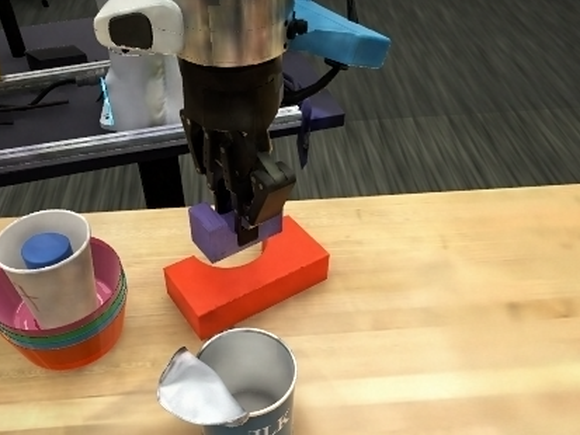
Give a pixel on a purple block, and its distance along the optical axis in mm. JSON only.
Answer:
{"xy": [214, 235], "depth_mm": 487}

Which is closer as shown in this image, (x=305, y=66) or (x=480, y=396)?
(x=480, y=396)

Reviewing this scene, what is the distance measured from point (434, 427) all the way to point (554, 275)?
238mm

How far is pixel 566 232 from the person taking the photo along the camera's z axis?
0.678 metres

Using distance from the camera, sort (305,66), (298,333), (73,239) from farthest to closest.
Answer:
(305,66), (298,333), (73,239)

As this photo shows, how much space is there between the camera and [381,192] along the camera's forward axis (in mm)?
2374

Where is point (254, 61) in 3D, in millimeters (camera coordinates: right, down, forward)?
(-23, -101, 385)

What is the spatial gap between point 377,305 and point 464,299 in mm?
88

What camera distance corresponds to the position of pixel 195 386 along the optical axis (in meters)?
0.388

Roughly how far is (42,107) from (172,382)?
2.623 feet

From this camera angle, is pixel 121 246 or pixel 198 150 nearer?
pixel 198 150

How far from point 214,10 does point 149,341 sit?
1.033 feet

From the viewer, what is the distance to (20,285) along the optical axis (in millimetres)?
463

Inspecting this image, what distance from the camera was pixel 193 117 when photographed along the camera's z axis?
427 mm

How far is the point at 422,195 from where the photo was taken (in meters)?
0.725

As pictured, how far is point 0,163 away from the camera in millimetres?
894

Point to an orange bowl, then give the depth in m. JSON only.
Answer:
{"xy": [79, 357], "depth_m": 0.494}

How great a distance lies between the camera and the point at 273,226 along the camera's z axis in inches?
20.81

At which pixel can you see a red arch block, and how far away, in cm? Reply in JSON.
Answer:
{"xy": [278, 267], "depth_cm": 57.0}

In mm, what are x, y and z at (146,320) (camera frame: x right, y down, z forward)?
(-141, 102, 560)
